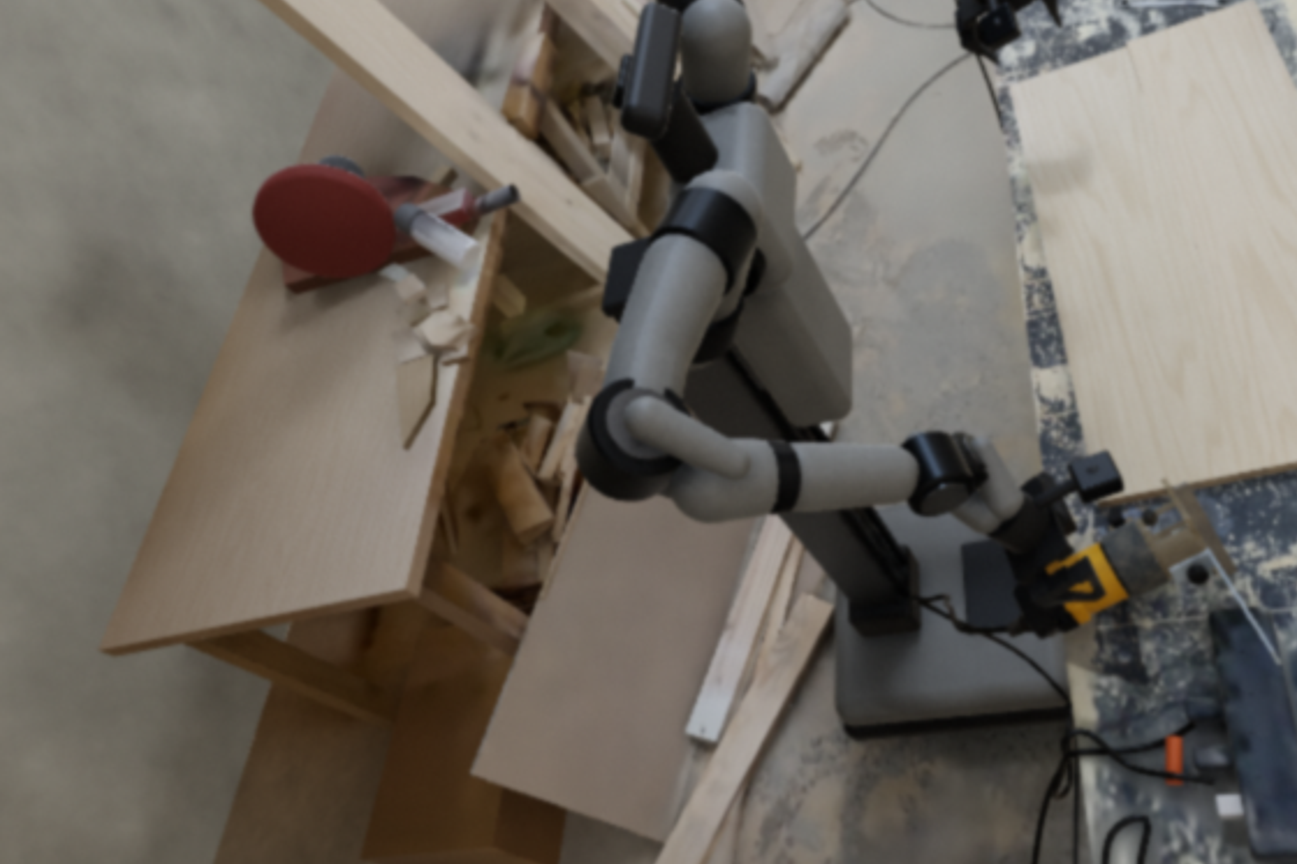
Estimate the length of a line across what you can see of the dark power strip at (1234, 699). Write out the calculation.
Actual size ~ 24.2 cm
Edges: (1215, 609), (1270, 861)
Size in pixels = sqrt((1270 - 1215)**2 + (861 - 609)**2) = 258 px
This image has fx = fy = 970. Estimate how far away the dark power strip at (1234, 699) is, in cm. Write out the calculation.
Depth = focal length * actual size / size in pixels = 970 * 24.2 / 258 = 91.0 cm
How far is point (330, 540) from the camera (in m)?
1.772
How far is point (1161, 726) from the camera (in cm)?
100.5
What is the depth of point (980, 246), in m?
2.669
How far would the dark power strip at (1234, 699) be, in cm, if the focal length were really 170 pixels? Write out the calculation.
Depth = focal length * actual size / size in pixels = 170 * 24.2 / 258 = 15.9 cm
